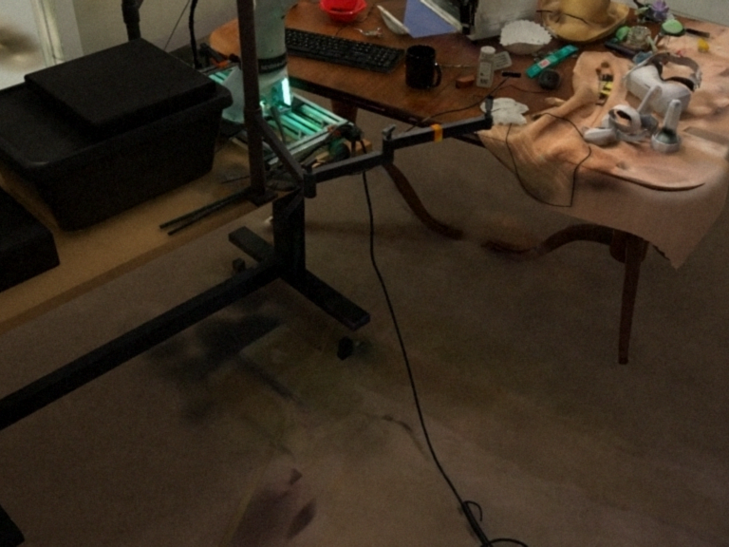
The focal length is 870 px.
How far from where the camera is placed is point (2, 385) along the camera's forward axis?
2595 millimetres

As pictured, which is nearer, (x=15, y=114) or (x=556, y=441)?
(x=15, y=114)

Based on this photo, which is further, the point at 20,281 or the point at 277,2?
the point at 277,2

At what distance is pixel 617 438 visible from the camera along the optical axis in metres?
2.46

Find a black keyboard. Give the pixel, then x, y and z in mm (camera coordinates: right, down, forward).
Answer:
(352,58), at (-34, -621, 2511)

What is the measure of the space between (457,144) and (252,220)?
0.98 meters

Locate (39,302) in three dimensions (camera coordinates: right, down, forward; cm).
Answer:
(-64.2, 5.7, 174.3)

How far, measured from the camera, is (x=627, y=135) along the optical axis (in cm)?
223.7

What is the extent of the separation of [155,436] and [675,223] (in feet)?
4.94

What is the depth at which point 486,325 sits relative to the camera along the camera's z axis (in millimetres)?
2814

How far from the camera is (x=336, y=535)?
2214 mm

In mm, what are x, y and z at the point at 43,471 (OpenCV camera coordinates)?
(-859, 530, 2359)

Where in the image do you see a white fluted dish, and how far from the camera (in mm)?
(524, 40), 2650 mm

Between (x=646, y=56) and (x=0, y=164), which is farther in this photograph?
(x=646, y=56)

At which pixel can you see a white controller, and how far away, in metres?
(669, 137), 2.158 metres

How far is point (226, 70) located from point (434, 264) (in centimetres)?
102.3

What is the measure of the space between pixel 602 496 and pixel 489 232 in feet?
3.86

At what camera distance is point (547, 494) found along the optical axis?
231.3cm

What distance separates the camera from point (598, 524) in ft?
7.35

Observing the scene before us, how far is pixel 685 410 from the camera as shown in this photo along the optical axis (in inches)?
100.06
